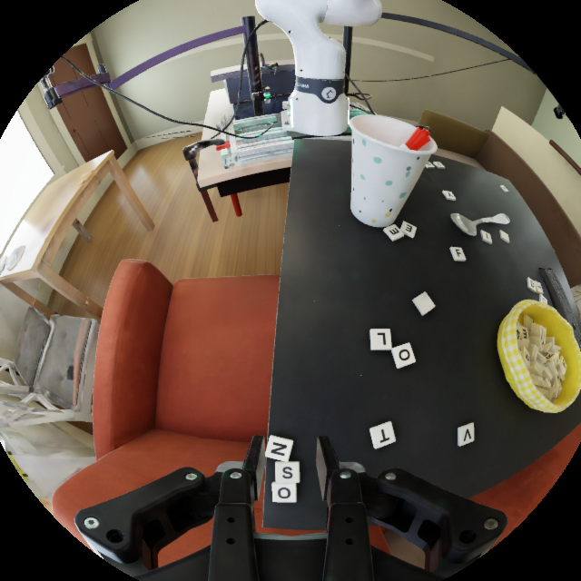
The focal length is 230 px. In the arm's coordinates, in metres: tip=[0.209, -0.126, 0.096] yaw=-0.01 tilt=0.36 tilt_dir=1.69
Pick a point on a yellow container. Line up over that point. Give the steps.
Yellow container: at (505, 349)
Going straight down, the gripper lands at: (293, 436)
Error right in the picture ≈ 0.210 m
Error up in the picture ≈ 0.047 m
Picture right, in the arm's axes = (cos(yaw), sin(yaw)) = (cos(-0.01), sin(-0.01)) = (1.000, -0.010)
Picture up, in the arm's axes = (-sin(yaw), cos(yaw)) = (0.010, 1.000)
Move = error right × picture right + error up × picture up = 0.210 × (1.000, -0.010) + 0.047 × (0.010, 1.000) = (0.210, 0.045) m
New position = tip + move = (0.209, -0.126) + (0.210, 0.045) = (0.419, -0.081) m
Distance to move = √(0.210² + 0.045²) = 0.215 m
Lined up before moving (within 0.02 m)? 0.215 ≥ 0.02, so no
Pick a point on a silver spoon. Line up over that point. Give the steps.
Silver spoon: at (468, 229)
Going straight down, the gripper lands at: (293, 436)
Error right in the picture ≈ 0.252 m
Error up in the picture ≈ 0.220 m
Picture right, in the arm's axes = (cos(yaw), sin(yaw)) = (cos(-0.01), sin(-0.01)) = (1.000, -0.010)
Picture up, in the arm's axes = (-sin(yaw), cos(yaw)) = (0.010, 1.000)
Move = error right × picture right + error up × picture up = 0.252 × (1.000, -0.010) + 0.220 × (0.010, 1.000) = (0.254, 0.217) m
New position = tip + move = (0.209, -0.126) + (0.254, 0.217) = (0.463, 0.091) m
Distance to move = √(0.254² + 0.217²) = 0.334 m
Lined up before moving (within 0.02 m)? 0.334 ≥ 0.02, so no
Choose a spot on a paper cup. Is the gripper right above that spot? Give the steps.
Paper cup: at (380, 182)
Going straight down, the gripper lands at: (293, 436)
Error right in the picture ≈ 0.088 m
Error up in the picture ≈ 0.208 m
Picture right, in the arm's axes = (cos(yaw), sin(yaw)) = (cos(-0.01), sin(-0.01)) = (1.000, -0.010)
Picture up, in the arm's axes = (-sin(yaw), cos(yaw)) = (0.010, 1.000)
Move = error right × picture right + error up × picture up = 0.088 × (1.000, -0.010) + 0.208 × (0.010, 1.000) = (0.090, 0.207) m
New position = tip + move = (0.209, -0.126) + (0.090, 0.207) = (0.299, 0.081) m
Distance to move = √(0.090² + 0.207²) = 0.226 m
Lined up (within 0.02 m)? 0.226 ≥ 0.02, so no
